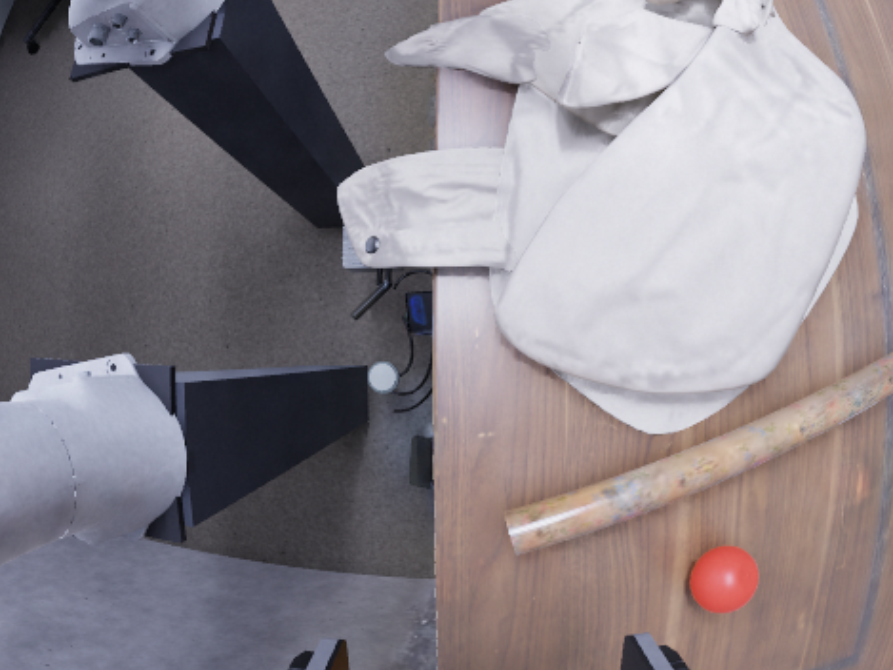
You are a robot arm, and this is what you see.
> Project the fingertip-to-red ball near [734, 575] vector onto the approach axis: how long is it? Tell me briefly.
8.6 inches or so.
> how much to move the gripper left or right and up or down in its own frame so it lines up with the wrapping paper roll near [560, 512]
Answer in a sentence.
To center the wrapping paper roll near [560, 512] on the tool axis, the gripper moves 2.6 inches to the right and 1.2 inches down.
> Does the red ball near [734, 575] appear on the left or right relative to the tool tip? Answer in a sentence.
For the red ball near [734, 575], it's right.
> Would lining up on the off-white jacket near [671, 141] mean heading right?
yes
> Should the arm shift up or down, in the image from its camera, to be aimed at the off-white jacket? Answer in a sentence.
It's up.
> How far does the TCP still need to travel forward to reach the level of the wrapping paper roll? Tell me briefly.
About 9.6 inches, forward only.
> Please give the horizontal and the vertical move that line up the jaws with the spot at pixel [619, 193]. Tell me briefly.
Roughly 4.0 inches to the right and 8.1 inches up.
